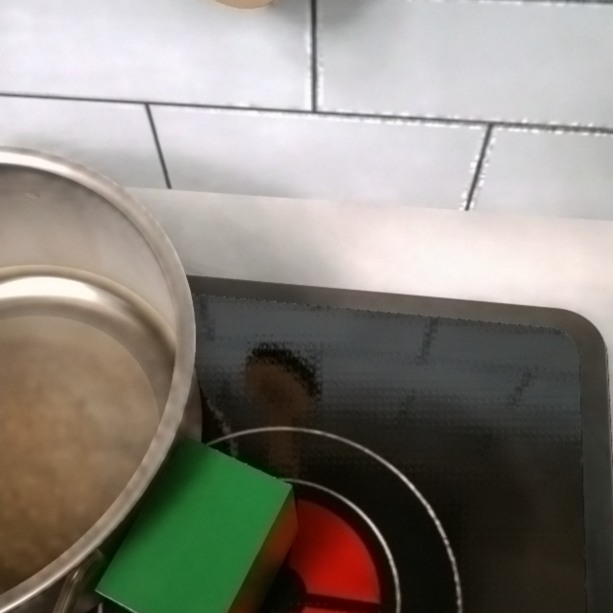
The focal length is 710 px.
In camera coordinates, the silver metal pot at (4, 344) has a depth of 0.21 m.
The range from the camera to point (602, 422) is 0.19 m.
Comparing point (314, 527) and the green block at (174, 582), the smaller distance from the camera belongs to the green block at (174, 582).
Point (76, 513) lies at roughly 0.18 m from the camera.
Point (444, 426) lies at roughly 0.19 m from the camera.
